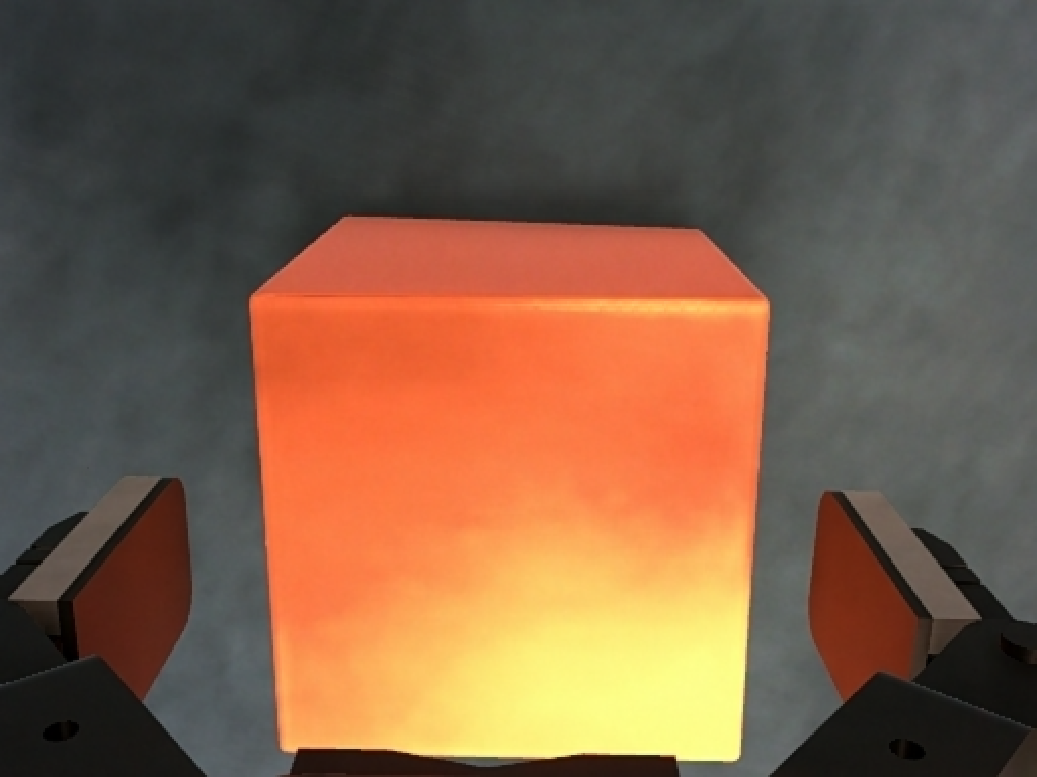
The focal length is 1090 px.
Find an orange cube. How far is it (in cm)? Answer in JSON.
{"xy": [509, 415], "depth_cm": 14.8}
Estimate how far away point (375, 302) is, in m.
0.14
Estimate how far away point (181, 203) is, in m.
0.21
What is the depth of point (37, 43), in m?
0.20
